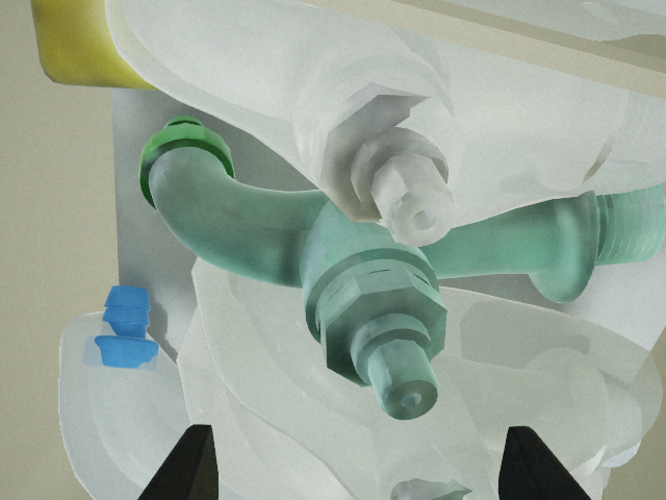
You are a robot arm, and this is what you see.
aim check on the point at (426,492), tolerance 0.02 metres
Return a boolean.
false
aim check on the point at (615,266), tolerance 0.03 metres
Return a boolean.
false
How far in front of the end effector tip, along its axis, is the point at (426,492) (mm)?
15 millimetres
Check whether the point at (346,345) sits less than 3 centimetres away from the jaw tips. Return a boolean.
true
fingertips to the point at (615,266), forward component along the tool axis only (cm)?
6.8 centimetres
